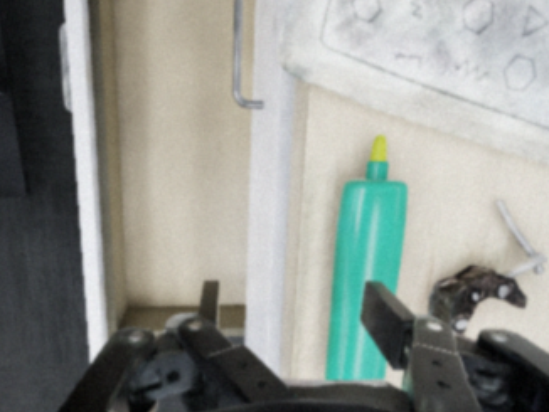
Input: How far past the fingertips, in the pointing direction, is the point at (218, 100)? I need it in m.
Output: 0.387 metres
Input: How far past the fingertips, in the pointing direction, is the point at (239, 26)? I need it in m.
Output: 0.213 metres
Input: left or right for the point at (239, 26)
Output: Left
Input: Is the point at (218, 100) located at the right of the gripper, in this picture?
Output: No
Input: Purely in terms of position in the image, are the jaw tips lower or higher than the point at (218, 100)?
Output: Lower
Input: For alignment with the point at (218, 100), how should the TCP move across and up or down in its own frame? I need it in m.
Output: 0.040 metres to the left / 0.113 metres up
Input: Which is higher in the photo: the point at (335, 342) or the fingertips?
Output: The fingertips
